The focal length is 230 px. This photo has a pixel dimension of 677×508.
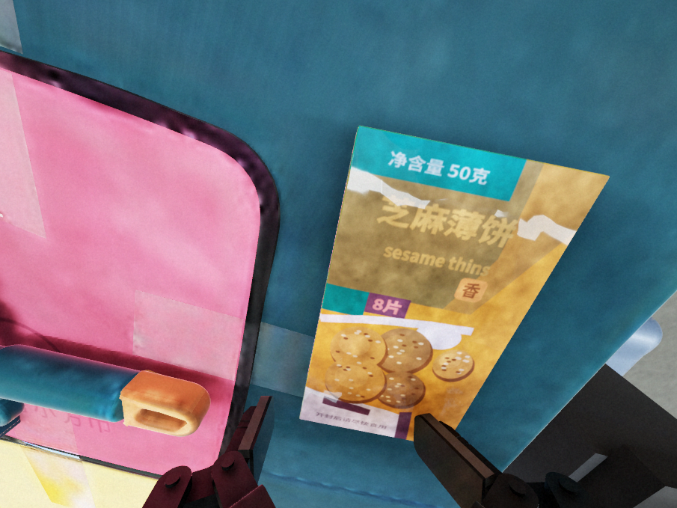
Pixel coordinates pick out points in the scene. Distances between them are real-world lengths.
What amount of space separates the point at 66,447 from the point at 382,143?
0.338m

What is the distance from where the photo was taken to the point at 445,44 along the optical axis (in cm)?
8.9

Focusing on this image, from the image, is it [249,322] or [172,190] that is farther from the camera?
[249,322]

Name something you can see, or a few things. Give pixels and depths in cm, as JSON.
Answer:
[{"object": "snack box", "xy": [475, 275], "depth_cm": 9.5}]

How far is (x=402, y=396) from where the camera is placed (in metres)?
0.120

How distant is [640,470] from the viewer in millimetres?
155

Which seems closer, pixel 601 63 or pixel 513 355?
pixel 601 63

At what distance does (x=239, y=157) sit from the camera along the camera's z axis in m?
0.102

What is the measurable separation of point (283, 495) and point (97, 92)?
1.016ft

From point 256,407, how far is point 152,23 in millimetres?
177

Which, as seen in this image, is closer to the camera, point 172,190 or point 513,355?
point 172,190

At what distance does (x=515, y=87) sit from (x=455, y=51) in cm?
2.7

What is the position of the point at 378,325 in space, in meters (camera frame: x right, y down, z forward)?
(0.018, 0.032, 0.105)

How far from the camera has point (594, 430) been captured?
0.189 metres

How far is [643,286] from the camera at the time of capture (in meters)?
0.121

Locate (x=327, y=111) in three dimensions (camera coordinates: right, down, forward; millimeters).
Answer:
(-5, -58, 98)

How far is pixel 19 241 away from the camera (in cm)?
12.0

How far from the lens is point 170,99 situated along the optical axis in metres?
0.097
